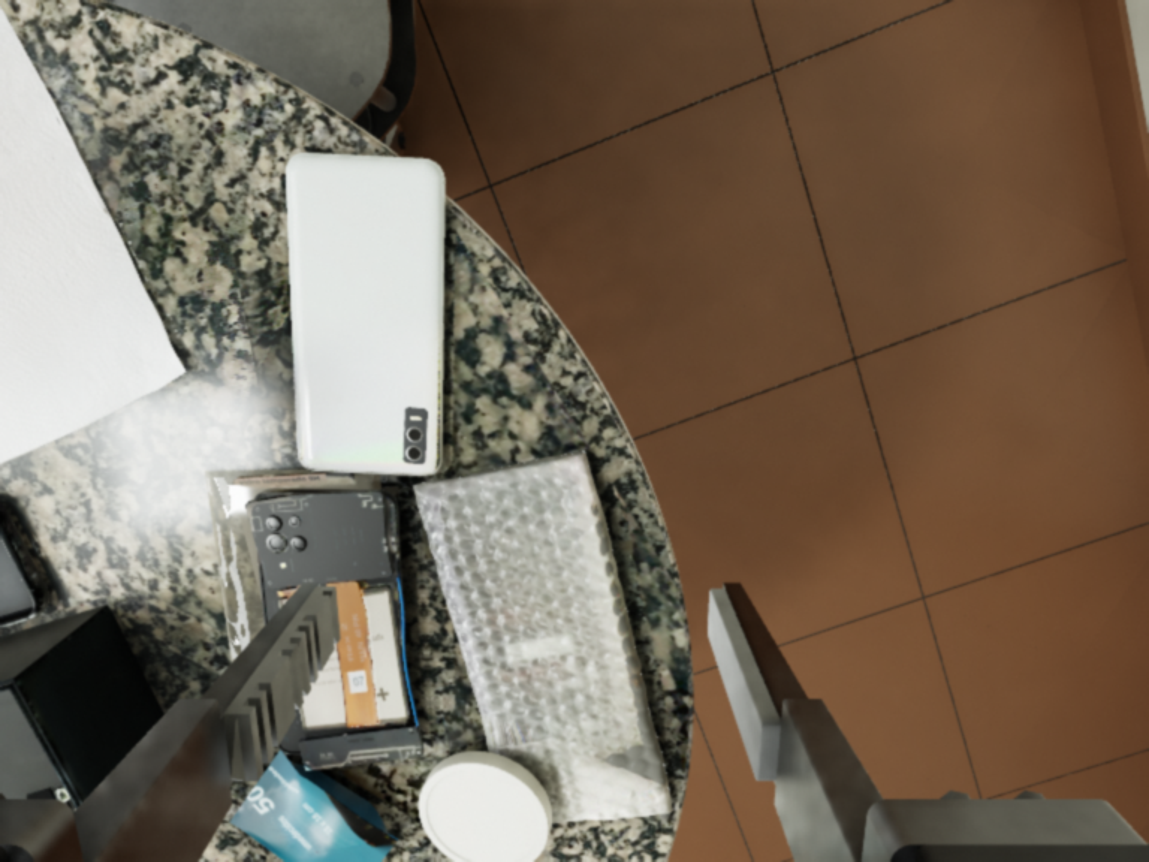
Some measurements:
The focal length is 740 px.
What length does the white phone at <386, 389> have (millimeters)?
In real life, the white phone at <386, 389> is about 156 millimetres long.

From this photo, how wide is the white phone at <386, 389> (millimeters)?
The real-world width of the white phone at <386, 389> is close to 74 millimetres.

Give me the width of the bubble wrap pouch, please. Answer in millimeters.
The bubble wrap pouch is approximately 95 millimetres in width.

